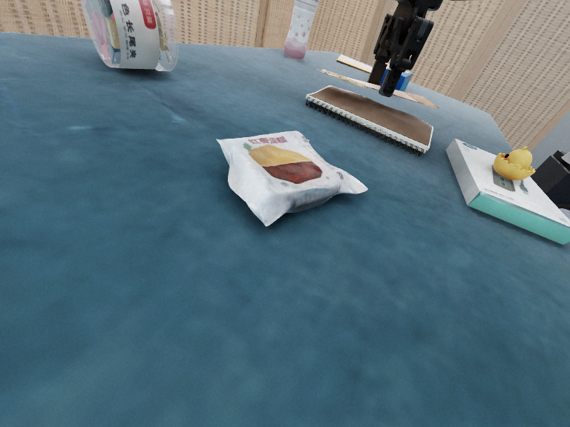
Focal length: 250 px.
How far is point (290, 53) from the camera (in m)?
0.697
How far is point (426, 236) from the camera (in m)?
0.219
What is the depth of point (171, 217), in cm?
15.8
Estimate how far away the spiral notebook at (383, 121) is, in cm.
40.6
